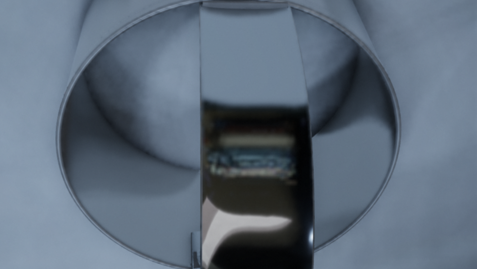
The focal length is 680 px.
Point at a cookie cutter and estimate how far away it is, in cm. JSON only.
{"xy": [280, 194], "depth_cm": 8.8}
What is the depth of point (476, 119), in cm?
16.4
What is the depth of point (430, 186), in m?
0.177
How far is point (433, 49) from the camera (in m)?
0.153
